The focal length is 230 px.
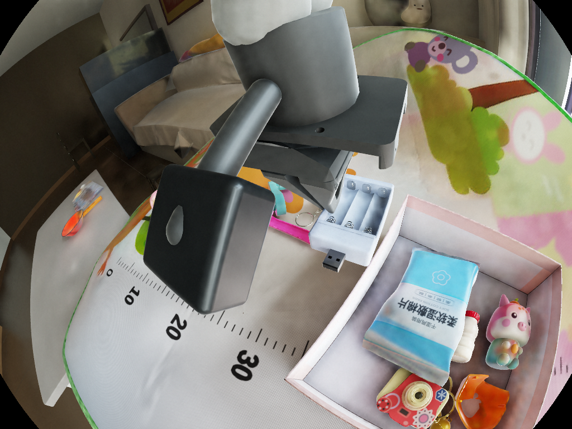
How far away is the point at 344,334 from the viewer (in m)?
0.186

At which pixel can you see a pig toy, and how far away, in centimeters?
[509,320], 11.0 centimeters

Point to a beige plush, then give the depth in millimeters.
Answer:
[415,15], 584 millimeters

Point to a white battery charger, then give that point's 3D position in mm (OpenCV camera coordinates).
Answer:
(349, 236), at (44, 15, 150)

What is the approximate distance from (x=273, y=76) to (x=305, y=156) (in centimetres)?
4.1

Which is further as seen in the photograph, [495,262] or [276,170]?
[495,262]

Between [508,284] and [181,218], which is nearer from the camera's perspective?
[181,218]

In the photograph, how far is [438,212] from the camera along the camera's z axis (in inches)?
7.30

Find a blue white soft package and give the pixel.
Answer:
(411, 339)

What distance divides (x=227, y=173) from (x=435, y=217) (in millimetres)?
208

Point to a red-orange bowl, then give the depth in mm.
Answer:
(75, 224), 707 mm

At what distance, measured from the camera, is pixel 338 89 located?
0.271ft

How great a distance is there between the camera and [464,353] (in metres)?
0.119

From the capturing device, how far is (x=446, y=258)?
17.0 centimetres

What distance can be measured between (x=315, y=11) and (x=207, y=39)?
199.5 centimetres

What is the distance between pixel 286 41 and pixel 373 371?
23.3cm

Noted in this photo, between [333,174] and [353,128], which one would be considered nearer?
[353,128]

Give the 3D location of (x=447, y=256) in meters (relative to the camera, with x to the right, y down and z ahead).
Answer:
(0.165, 0.043, 0.188)

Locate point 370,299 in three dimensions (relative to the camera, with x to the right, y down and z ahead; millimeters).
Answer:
(84, 85, 204)

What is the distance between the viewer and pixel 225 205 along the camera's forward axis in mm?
56

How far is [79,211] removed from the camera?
71.5 centimetres

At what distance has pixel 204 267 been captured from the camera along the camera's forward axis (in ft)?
0.186
